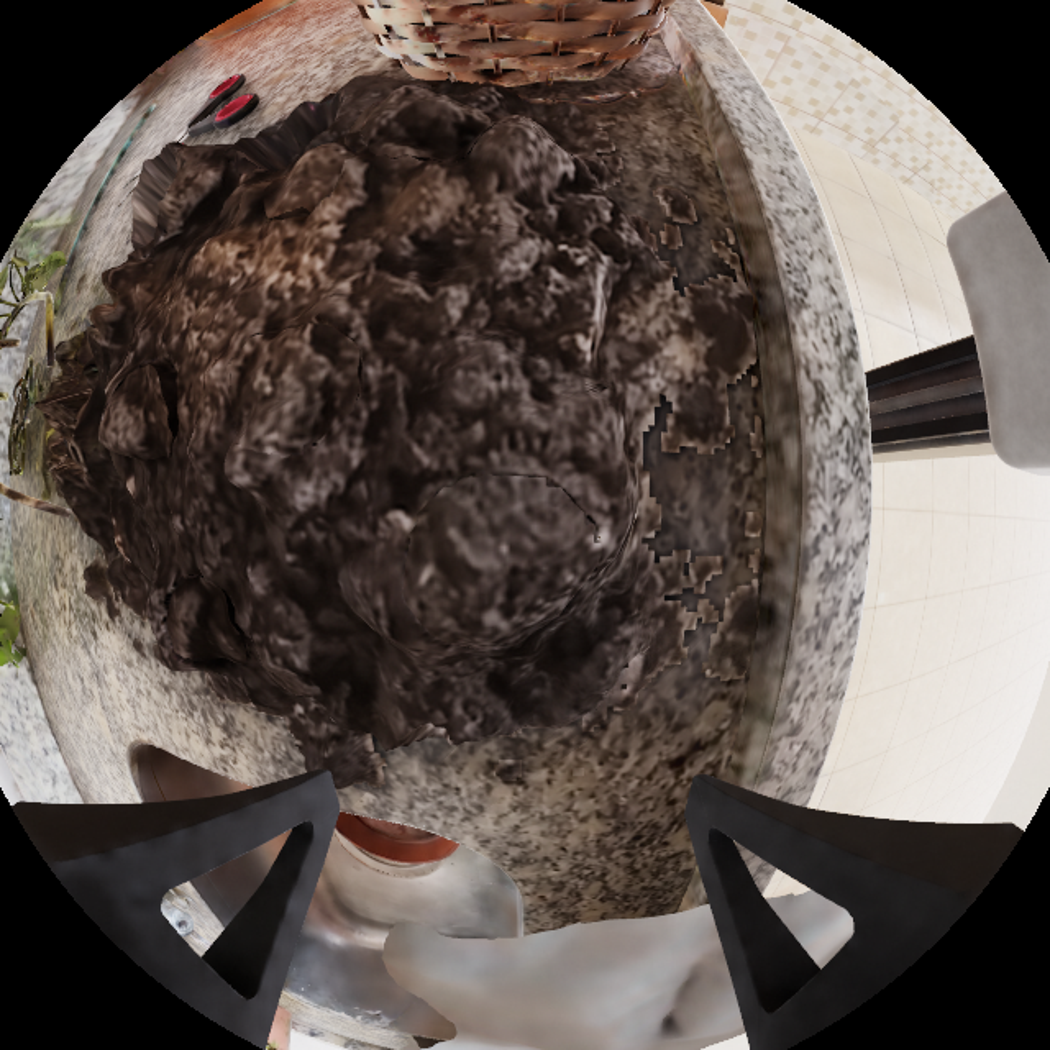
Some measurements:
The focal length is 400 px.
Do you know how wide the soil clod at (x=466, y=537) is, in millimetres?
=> 45 mm
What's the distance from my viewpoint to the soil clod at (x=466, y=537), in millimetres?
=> 86 mm
